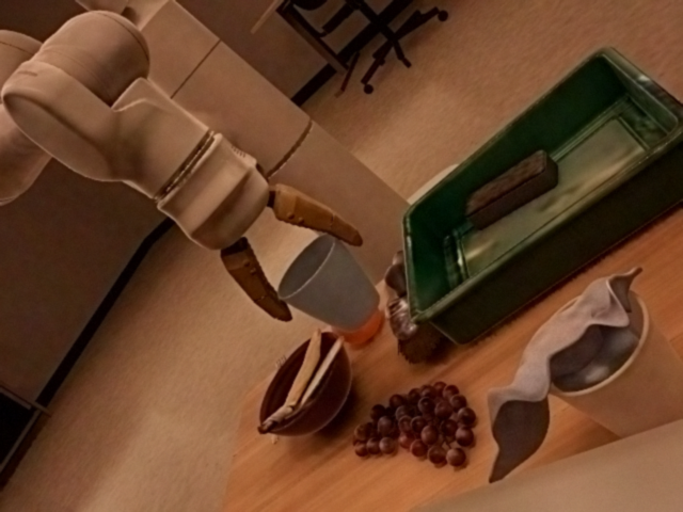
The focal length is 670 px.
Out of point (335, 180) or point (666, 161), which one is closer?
point (666, 161)

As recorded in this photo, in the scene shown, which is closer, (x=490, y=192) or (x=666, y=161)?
(x=666, y=161)

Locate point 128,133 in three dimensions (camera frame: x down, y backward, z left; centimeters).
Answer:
(-9.9, -54.3, 17.3)

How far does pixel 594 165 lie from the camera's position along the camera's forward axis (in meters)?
0.793

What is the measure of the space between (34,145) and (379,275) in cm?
75.7

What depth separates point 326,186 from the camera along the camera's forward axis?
47.90 inches

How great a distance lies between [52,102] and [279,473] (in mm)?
578

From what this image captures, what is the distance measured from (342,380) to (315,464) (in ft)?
0.368

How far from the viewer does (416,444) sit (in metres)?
0.684

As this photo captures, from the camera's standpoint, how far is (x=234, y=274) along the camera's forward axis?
0.612 meters

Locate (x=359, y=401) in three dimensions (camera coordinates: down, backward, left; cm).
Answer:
(18.8, -86.0, -2.3)

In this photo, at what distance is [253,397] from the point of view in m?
1.131

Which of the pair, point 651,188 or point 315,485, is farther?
point 315,485

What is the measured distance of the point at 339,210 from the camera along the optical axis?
4.049 feet

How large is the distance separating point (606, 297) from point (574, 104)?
45.6cm

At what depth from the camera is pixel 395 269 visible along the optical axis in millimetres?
892

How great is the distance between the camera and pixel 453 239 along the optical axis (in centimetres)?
94.6
